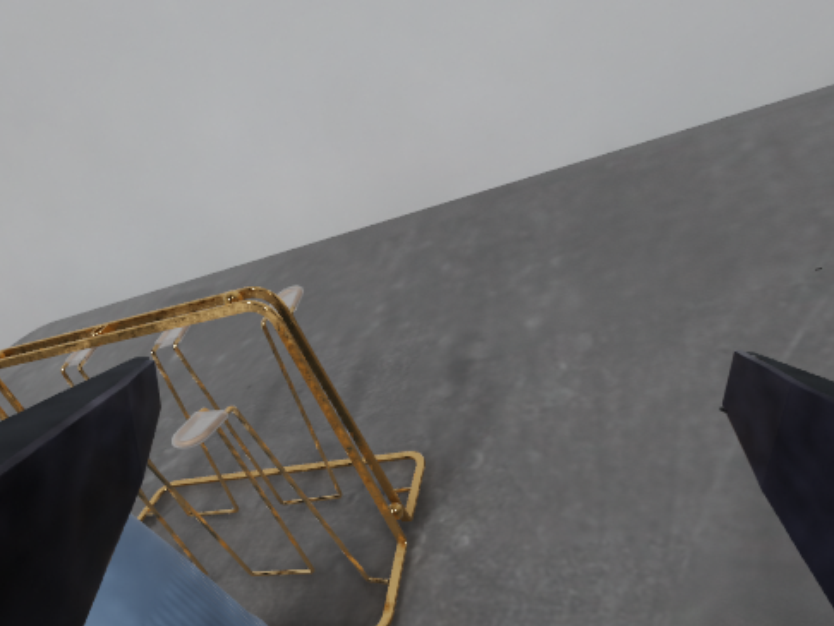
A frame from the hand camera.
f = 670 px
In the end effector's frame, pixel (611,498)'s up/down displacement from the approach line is 182 mm down.
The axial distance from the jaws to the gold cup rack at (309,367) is 193 mm.
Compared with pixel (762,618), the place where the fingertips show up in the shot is higher.
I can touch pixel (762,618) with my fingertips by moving 149 mm right, 174 mm down and 106 mm forward.
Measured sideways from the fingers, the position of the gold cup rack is 41 mm left.
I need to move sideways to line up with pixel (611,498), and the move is 115 mm right.
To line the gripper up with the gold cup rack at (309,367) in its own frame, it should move 41 mm left and 107 mm down.
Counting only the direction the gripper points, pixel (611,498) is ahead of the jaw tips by 187 mm.
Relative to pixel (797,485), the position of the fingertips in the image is higher.
